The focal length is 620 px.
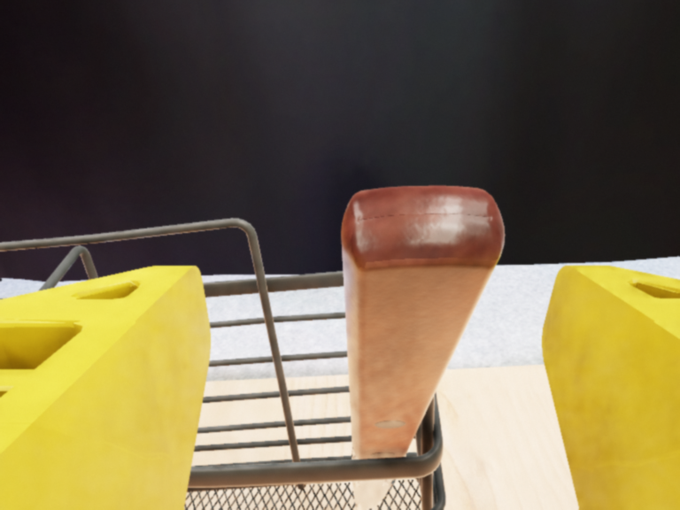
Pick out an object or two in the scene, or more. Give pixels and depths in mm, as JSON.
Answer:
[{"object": "black wire utensil holder", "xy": [227, 476], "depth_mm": 135}, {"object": "knife", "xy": [397, 235], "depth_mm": 60}]

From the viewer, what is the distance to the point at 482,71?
1040 millimetres

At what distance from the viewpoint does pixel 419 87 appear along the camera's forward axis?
105.4 cm

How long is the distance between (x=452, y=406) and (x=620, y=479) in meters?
0.270

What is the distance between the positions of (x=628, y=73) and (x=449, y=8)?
0.319m

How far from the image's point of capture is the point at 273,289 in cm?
20.4

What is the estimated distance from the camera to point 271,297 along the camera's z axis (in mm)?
1504

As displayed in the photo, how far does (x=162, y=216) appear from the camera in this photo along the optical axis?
4.095ft

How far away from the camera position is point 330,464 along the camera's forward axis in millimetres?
133

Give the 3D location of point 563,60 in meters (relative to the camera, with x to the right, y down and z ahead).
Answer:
(0.367, -0.319, 1.020)

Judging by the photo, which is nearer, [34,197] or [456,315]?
[456,315]

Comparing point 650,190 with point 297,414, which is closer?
point 297,414

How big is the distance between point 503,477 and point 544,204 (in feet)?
3.107

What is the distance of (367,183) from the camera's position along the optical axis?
1157 millimetres

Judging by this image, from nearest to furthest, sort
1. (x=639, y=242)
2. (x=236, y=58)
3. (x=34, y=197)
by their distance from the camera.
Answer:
1. (x=236, y=58)
2. (x=639, y=242)
3. (x=34, y=197)

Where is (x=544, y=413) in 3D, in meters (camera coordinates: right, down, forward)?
(0.103, 0.080, 0.314)

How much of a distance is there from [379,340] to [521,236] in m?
1.172

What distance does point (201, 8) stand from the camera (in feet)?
3.376
